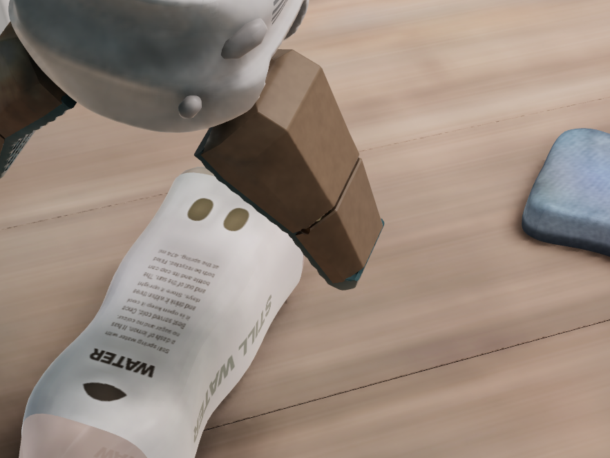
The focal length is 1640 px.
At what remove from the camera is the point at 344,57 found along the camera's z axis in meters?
0.878

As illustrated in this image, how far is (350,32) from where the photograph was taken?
0.896m

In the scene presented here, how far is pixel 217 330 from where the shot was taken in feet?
2.120

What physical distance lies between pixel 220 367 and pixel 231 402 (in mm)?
37

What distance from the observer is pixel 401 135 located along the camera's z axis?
0.829 m

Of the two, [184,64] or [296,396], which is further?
[296,396]

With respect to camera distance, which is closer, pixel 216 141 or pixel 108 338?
pixel 216 141

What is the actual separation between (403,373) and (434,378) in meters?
0.013

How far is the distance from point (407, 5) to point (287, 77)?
0.375 meters

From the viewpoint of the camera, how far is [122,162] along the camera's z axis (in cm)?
80.2

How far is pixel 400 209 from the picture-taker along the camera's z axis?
0.786 meters

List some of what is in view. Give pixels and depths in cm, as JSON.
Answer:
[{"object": "blue grey sponge", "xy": [589, 169], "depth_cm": 78.4}]

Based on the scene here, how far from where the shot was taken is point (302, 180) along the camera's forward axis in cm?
56.2

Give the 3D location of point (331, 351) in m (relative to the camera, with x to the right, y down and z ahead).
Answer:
(0.011, 0.053, 0.712)

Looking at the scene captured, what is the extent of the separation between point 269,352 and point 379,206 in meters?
0.112

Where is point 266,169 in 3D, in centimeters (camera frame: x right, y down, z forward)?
(-1.3, -2.0, 55.5)

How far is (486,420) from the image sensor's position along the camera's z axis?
2.248ft

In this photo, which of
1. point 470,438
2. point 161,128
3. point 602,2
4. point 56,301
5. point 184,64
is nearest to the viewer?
point 184,64
